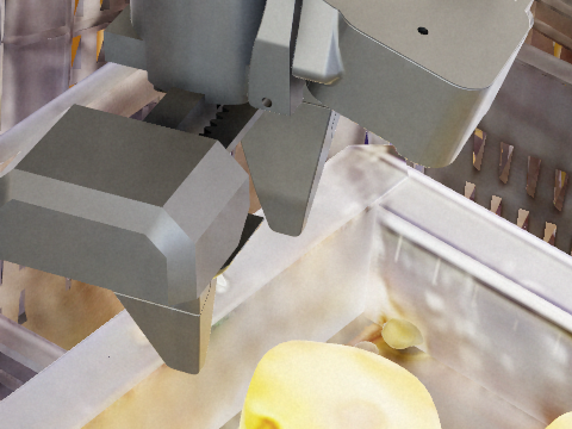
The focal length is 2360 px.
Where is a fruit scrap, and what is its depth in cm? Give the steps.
Position in the image: (402, 331)
Edges: (385, 341), (415, 326)
Apparent size = √((415 − 385)² + (341 − 326)²) = 34 px
Actual size ≈ 1.2 cm
Distance from the camera = focal length × actual size ÷ apparent size = 2360 × 1.2 ÷ 34 = 83.3 cm
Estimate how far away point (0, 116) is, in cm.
143.2
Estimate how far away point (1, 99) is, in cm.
142.6
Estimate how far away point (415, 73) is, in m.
0.632
